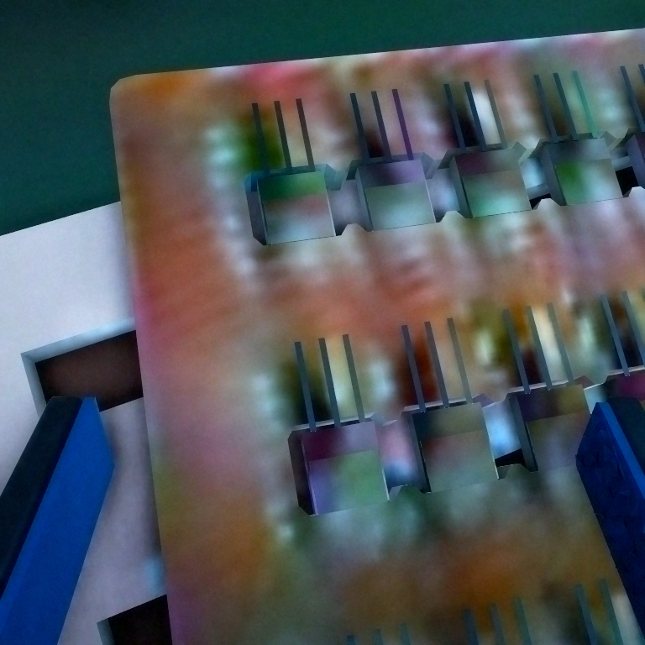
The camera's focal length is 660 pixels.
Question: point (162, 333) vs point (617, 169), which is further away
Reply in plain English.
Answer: Point (617, 169) is farther.

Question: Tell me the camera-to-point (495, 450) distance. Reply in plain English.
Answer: 15.5 centimetres or so.

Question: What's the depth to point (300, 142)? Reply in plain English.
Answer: It's about 16.0 centimetres away.

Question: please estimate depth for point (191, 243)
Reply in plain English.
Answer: 15.0 centimetres.

